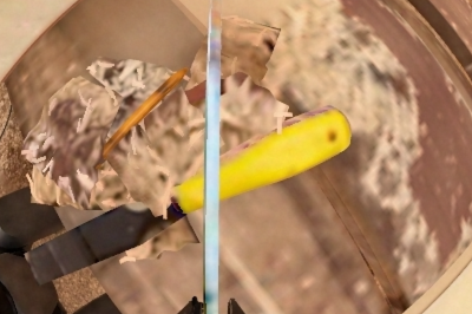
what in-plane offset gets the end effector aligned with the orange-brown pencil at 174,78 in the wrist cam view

left by 31 mm / up by 82 mm

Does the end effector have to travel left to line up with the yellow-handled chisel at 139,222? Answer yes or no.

yes

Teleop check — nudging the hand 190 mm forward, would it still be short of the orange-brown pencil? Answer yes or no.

no

